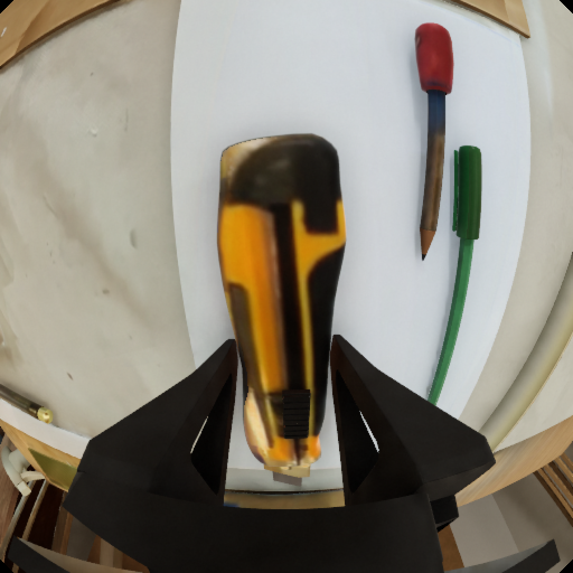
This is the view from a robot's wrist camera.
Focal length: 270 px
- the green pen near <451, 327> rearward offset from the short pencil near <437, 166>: 0.026 m
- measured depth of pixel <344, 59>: 0.074 m
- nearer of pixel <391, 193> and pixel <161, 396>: Pixel <161, 396>
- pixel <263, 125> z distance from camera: 0.084 m
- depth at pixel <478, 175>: 0.079 m
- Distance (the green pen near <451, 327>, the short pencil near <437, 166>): 0.070 m
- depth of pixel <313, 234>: 0.079 m
